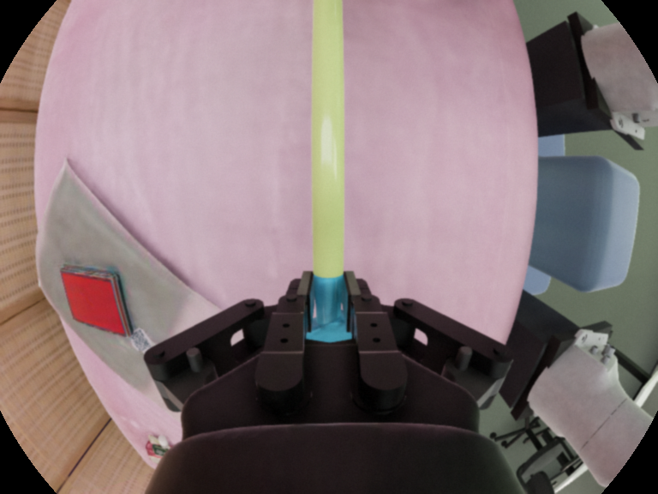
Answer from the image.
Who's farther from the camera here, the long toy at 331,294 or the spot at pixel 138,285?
spot at pixel 138,285

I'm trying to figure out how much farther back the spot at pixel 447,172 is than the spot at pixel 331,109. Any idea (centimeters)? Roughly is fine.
9

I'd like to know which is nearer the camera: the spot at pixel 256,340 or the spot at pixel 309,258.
spot at pixel 256,340

